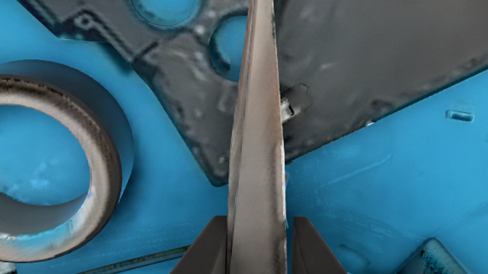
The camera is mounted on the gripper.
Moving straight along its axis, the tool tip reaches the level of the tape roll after 1.9cm.
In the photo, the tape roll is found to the left of the gripper.
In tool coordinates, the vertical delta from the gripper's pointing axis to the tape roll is 2.7cm up.
